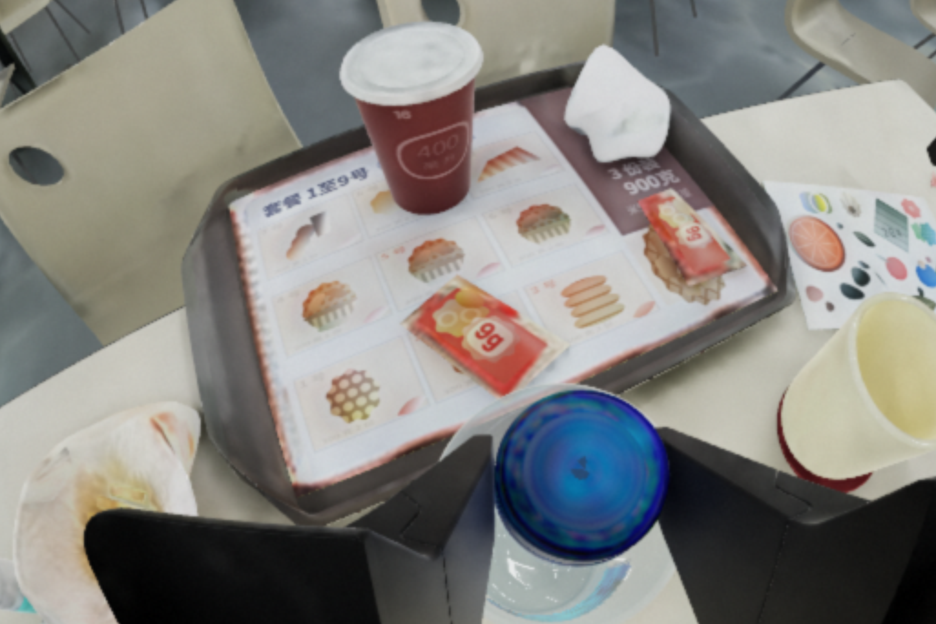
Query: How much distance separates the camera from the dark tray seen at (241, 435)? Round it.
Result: Roughly 31 centimetres.
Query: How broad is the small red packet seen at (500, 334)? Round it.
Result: Roughly 5 centimetres.
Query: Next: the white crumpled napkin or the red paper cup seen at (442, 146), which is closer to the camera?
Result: The red paper cup.
